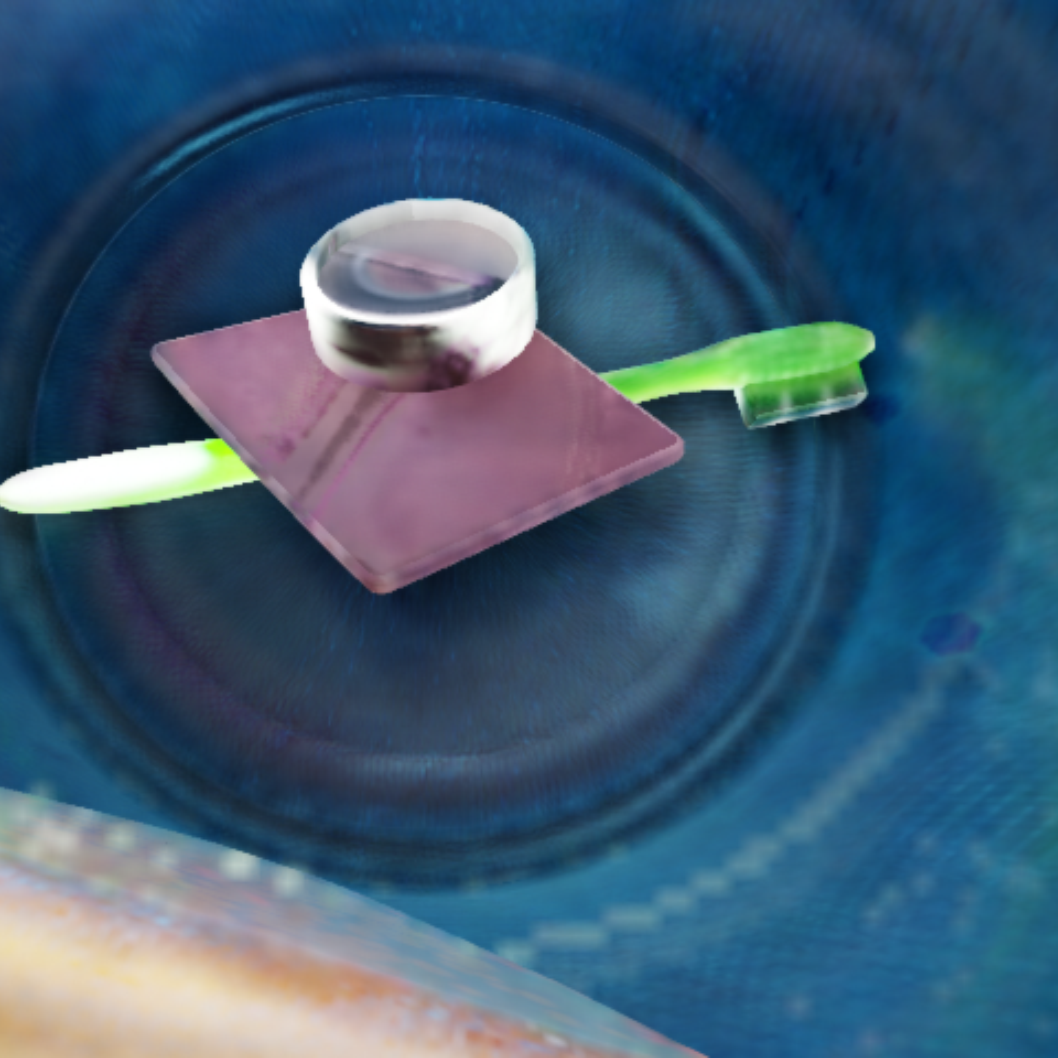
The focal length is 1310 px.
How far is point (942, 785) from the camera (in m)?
0.184
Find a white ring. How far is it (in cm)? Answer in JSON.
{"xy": [452, 292], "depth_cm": 26.5}
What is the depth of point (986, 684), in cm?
19.9
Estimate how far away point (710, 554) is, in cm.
27.9
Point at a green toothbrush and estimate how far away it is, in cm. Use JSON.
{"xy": [794, 360], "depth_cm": 26.6}
